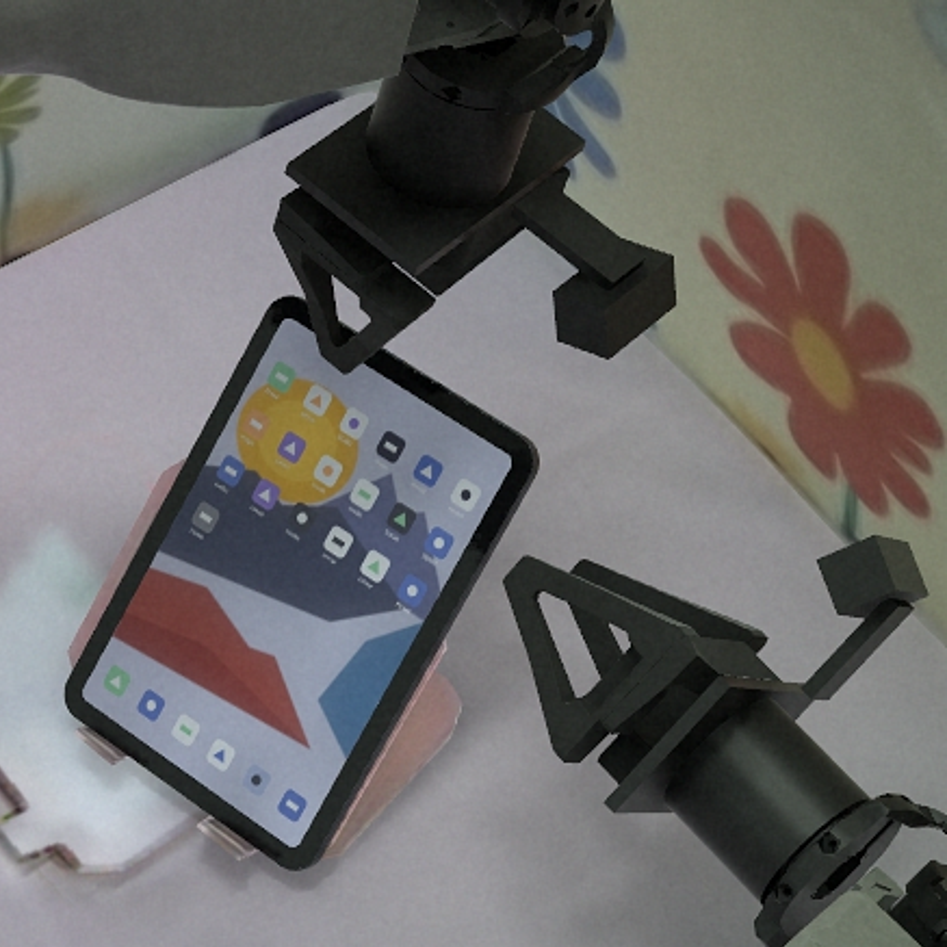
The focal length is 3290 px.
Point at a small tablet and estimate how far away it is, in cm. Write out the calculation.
Position in the image: (287, 616)
Endpoints: (177, 791), (415, 367)
Size in pixels = sqrt((415 - 177)^2 + (791 - 367)^2) = 486 px
Actual size: about 20.3 cm
Depth = focal length * actual size / size in pixels = 3290 * 20.3 / 486 = 137.4 cm
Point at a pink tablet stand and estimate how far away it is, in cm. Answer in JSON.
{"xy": [408, 753], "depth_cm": 139.3}
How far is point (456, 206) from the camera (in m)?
1.225
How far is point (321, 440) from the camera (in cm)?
135.0
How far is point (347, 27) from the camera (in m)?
1.117
